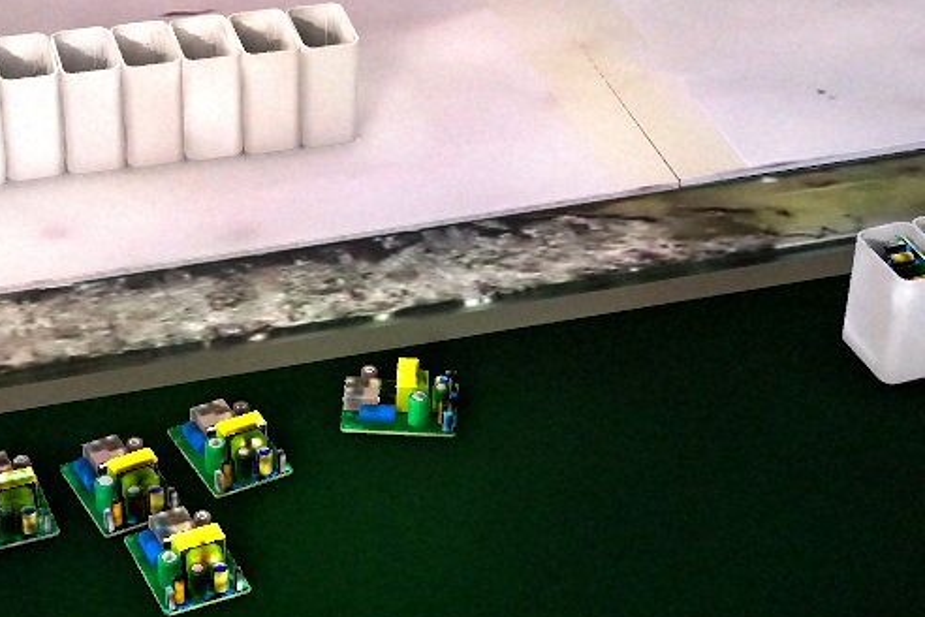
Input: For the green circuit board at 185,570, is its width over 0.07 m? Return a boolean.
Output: false
